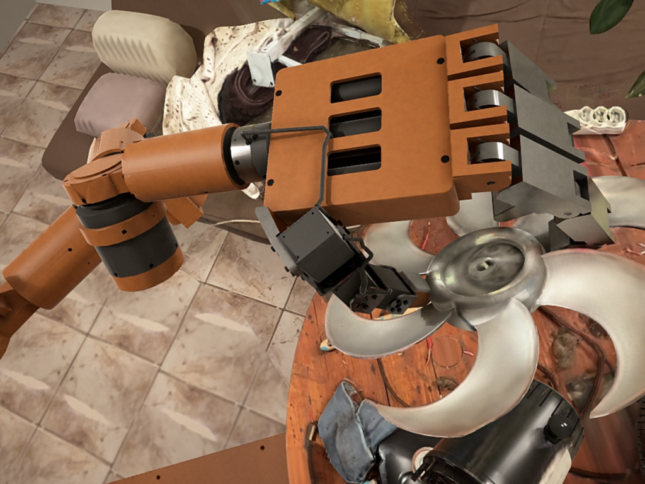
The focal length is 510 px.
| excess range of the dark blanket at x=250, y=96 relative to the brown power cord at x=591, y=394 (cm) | 60 |
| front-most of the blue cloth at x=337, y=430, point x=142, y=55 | blue cloth at x=337, y=430 |
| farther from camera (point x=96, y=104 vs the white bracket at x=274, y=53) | point x=96, y=104 |
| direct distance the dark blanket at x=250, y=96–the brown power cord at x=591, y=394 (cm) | 105 |
